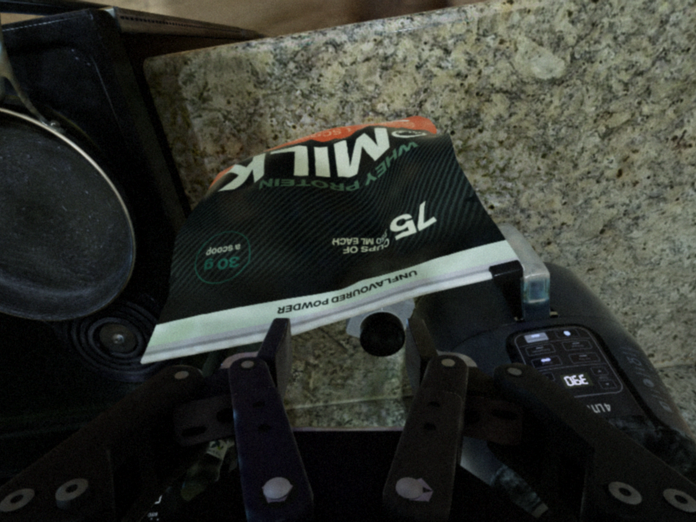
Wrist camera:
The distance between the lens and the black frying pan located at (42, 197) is 51.0 cm.
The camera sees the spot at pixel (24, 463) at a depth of 65.0 cm.
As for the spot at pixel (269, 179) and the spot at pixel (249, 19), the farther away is the spot at pixel (249, 19).
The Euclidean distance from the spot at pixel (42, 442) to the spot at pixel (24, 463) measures 3.8 cm.
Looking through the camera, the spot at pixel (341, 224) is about 36.2 cm away.
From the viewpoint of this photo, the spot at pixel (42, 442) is 68.1 cm away.
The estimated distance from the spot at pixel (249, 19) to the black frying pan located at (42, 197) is 101.7 cm.
